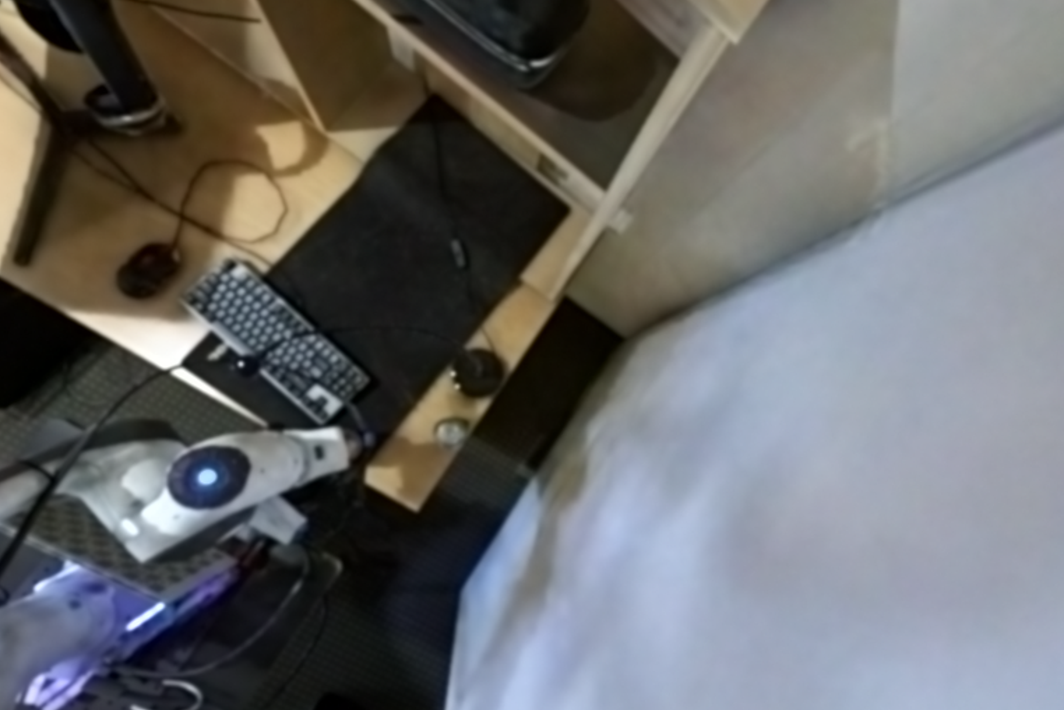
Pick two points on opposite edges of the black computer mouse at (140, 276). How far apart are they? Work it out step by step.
True size ≈ 12.5 cm
Edge pixels: (123, 294), (171, 246)
Size in the image = √((171 − 123)² + (294 − 246)²) = 68 px
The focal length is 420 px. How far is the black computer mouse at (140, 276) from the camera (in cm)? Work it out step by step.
Depth = focal length × true size / size in the image = 420 × 12.5 / 68 = 77.2 cm
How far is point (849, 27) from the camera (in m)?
0.49
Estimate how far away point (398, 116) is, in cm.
93.7
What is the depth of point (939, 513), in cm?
33.1
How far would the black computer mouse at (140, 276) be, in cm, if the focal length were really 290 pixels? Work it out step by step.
Depth = focal length × true size / size in the image = 290 × 12.5 / 68 = 53.3 cm
